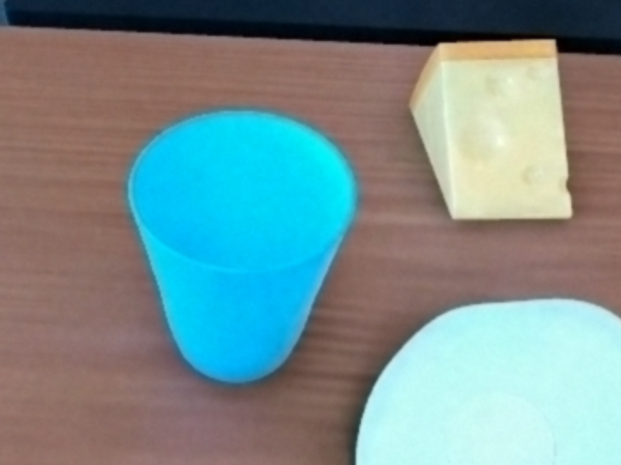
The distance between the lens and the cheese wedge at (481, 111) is nineteen centimetres.
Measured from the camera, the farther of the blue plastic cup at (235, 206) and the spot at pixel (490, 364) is the blue plastic cup at (235, 206).
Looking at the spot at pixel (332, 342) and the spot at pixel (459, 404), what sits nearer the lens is the spot at pixel (459, 404).
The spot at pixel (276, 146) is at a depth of thirteen centimetres.
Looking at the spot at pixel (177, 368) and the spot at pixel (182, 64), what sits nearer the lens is the spot at pixel (177, 368).
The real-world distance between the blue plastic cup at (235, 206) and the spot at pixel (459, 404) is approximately seven centimetres.
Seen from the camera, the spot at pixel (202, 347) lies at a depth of thirteen centimetres.
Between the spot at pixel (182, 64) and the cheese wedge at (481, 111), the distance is eleven centimetres.
